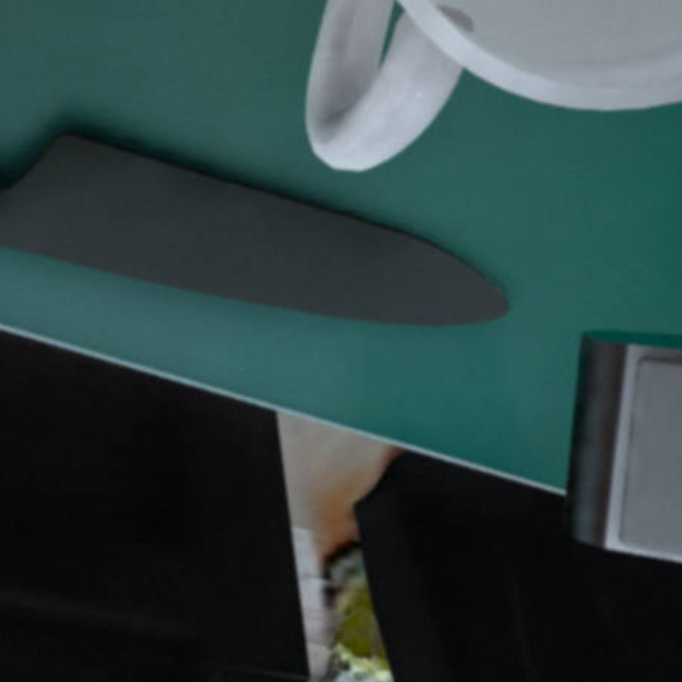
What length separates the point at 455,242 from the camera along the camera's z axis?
1.081 feet

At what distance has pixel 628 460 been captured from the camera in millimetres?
139

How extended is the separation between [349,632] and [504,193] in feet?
3.744

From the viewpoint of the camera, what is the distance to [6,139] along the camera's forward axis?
0.274m

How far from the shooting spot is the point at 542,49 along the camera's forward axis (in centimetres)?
16.1

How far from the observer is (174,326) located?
0.333 meters

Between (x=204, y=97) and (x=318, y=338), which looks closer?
(x=204, y=97)

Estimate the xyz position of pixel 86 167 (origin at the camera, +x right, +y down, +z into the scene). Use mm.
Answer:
(-69, -47, 275)

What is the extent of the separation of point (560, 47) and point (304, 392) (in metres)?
0.220

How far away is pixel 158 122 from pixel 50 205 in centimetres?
3.7

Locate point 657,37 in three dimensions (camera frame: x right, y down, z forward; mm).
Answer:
(49, -47, 160)

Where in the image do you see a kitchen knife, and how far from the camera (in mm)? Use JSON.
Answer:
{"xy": [69, 192], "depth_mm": 278}

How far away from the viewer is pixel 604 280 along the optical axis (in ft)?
1.161

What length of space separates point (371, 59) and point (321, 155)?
23 mm

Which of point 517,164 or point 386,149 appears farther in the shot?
point 517,164

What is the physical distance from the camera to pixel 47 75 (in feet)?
0.865

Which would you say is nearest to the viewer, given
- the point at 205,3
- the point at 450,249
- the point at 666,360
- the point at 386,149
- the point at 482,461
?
the point at 666,360

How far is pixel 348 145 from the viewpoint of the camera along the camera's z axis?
0.162m
